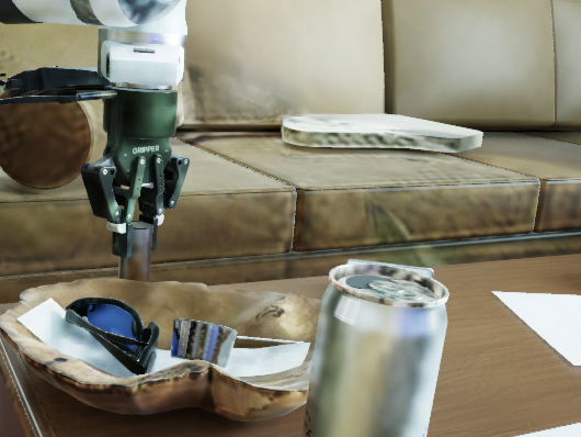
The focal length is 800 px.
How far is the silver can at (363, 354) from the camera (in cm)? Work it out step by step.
Real size ≈ 5.5 cm
Endpoints: (314, 347), (439, 366)
Size in the image = √((439 − 314)² + (366 − 347)²) = 126 px
Distance = focal length × real size ÷ size in the image = 800 × 5.5 ÷ 126 = 34.9 cm
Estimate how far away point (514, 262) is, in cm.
111.1
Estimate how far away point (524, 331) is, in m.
0.851
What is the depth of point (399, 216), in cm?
156.7
